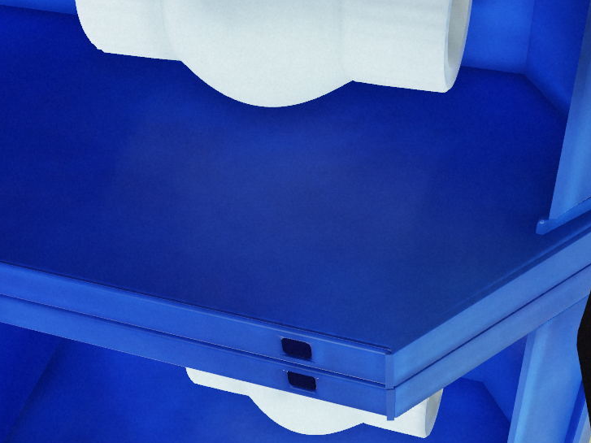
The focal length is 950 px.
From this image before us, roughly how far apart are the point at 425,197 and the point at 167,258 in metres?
0.050

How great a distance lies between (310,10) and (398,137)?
0.139 feet

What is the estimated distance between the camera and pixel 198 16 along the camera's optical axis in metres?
0.165

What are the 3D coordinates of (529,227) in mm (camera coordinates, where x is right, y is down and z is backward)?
(43, 1, -177)

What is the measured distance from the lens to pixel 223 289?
0.568ft

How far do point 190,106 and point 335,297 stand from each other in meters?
0.060

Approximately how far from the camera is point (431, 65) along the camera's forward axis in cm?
16.3

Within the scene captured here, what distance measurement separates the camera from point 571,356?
218 millimetres

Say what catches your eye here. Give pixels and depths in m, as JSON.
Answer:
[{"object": "white ball valve", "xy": [304, 38], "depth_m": 0.163}]

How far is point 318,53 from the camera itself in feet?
0.543

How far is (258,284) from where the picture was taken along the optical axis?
17.3 cm

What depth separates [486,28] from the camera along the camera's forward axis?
19.8cm

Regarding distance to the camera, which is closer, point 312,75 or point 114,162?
point 312,75

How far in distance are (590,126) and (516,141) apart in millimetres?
34

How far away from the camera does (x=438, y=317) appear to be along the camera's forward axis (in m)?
0.166

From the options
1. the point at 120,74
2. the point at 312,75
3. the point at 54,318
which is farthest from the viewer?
the point at 120,74

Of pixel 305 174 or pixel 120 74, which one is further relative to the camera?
pixel 120 74

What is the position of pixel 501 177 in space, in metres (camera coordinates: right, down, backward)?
(0.040, -0.008, -0.185)
